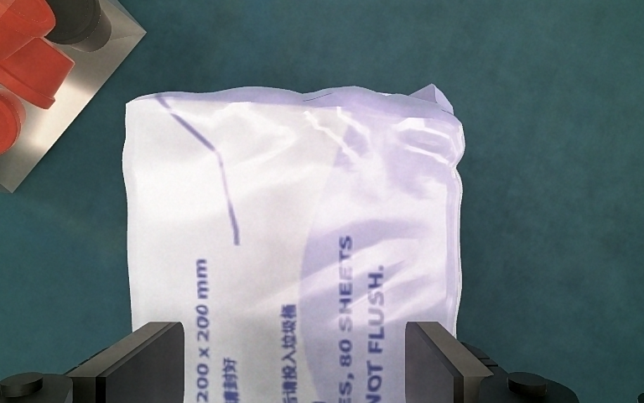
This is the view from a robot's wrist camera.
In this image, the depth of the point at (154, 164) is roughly 13.2cm.
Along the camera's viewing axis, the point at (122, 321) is 23.3cm out.
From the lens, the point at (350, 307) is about 13.3cm away.
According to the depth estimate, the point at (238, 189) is 13.0cm from the camera.
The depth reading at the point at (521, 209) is 23.7cm.
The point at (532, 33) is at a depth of 23.7cm.
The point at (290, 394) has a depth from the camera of 13.3cm.
